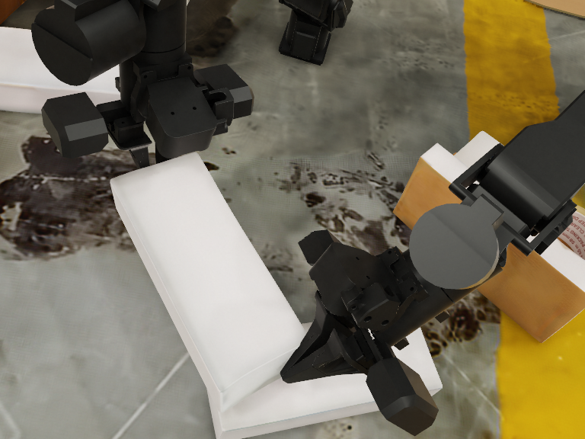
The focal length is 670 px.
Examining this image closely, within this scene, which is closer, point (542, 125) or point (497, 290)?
point (542, 125)

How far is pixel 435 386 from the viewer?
2.129ft

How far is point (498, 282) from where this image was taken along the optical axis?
74.1 centimetres

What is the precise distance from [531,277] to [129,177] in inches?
16.62

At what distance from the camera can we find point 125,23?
1.614ft

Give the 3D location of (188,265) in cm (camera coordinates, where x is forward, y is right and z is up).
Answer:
(59.2, -9.2, -4.1)

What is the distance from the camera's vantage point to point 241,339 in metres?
0.562

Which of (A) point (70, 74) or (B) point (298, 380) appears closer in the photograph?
(A) point (70, 74)

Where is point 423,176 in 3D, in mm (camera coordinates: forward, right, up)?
(740, 144, 48)

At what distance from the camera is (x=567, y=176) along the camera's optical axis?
50.1cm

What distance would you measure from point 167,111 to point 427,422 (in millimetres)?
321

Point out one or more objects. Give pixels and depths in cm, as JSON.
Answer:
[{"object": "white block", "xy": [186, 261], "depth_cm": 59.4}]

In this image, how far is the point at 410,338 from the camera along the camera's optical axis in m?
0.672

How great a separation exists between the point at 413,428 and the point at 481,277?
0.467 feet

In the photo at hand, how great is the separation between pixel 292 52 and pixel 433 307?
19.96 inches

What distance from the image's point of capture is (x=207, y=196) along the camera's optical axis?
63.6 centimetres

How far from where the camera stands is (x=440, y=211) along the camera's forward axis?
448mm
